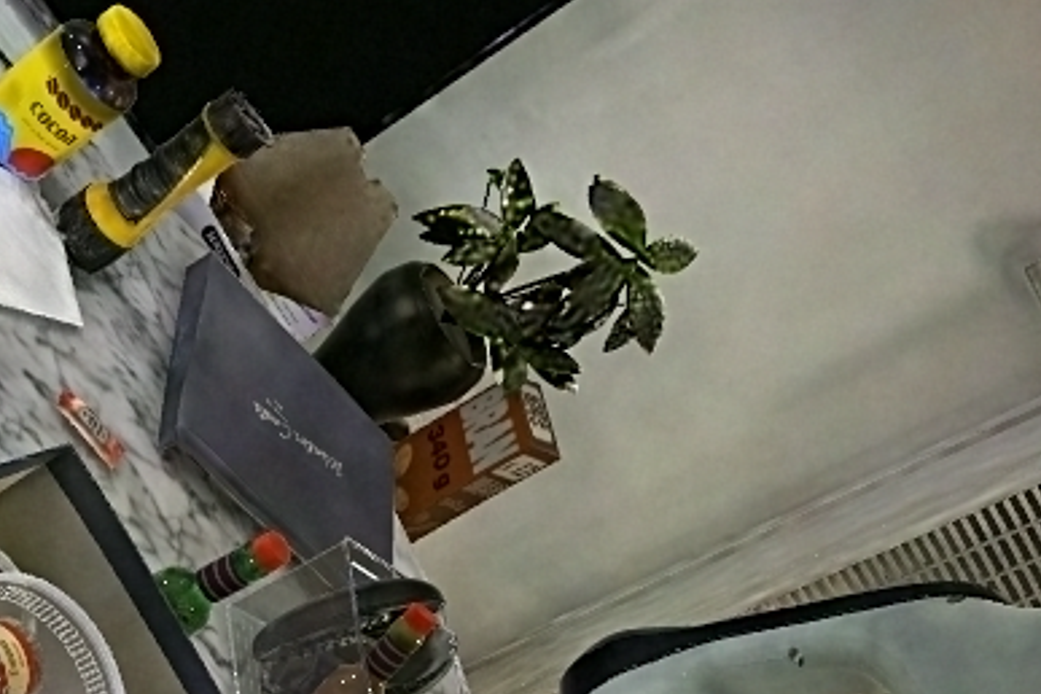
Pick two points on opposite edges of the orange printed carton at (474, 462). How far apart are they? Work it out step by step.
Physical size ~ 10.9 cm
Opposite edges: (446, 414), (492, 494)
Apparent size = sqrt((492 - 446)**2 + (494 - 414)**2) = 92 px
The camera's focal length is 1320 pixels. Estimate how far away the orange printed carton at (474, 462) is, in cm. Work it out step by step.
Distance from the camera = focal length * physical size / apparent size = 1320 * 10.9 / 92 = 156.4 cm
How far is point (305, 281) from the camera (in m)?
1.57
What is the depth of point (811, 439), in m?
1.90
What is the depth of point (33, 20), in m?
1.58
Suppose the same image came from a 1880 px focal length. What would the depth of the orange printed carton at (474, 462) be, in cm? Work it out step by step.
Distance from the camera = focal length * physical size / apparent size = 1880 * 10.9 / 92 = 222.7 cm
